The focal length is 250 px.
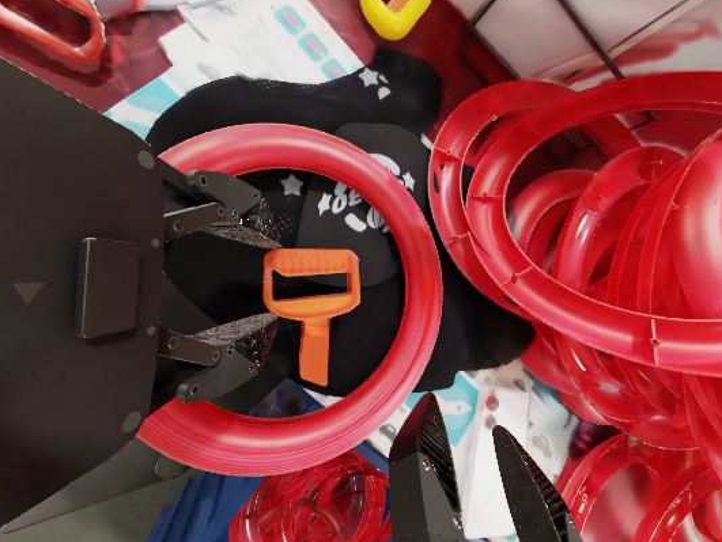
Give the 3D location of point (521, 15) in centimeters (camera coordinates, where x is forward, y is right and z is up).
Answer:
(29.2, 19.2, 30.8)

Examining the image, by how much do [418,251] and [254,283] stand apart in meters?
0.160

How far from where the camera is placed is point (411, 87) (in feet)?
0.933

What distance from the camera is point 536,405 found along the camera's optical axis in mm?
347

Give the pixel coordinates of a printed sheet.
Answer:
[212,44]

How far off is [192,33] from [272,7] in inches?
3.39

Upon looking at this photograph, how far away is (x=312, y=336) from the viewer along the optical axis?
19.7 cm

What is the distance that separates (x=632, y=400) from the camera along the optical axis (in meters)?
0.309

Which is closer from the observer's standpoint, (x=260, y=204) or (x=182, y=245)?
(x=260, y=204)

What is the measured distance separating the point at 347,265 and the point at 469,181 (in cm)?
21.4

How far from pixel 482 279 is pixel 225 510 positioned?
2.164 ft

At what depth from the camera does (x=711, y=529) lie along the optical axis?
1.297ft

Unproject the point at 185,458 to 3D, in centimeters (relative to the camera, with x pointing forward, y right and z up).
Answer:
(19.3, -13.0, -13.7)

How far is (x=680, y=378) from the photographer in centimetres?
28.0

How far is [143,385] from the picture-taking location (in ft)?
0.219

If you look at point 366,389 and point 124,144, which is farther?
point 366,389

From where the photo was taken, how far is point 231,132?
204 mm

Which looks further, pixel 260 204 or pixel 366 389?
pixel 366 389

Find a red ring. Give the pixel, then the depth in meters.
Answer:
[525,97], 0.327 meters
